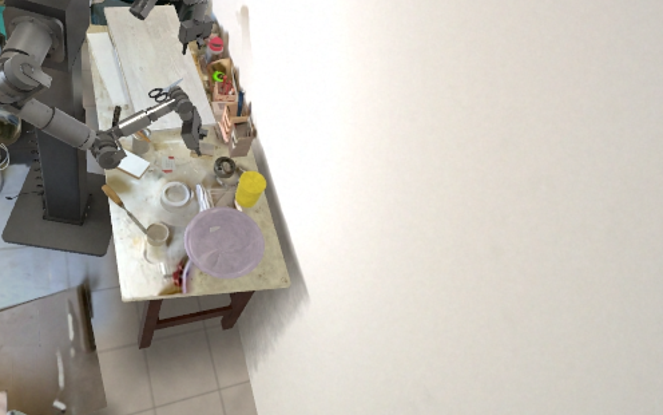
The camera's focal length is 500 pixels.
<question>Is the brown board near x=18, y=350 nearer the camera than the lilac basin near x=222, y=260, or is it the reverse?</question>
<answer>the lilac basin</answer>
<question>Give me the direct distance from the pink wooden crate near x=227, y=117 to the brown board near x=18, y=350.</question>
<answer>1.37 metres</answer>
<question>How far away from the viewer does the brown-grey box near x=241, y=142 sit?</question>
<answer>2.05 metres</answer>
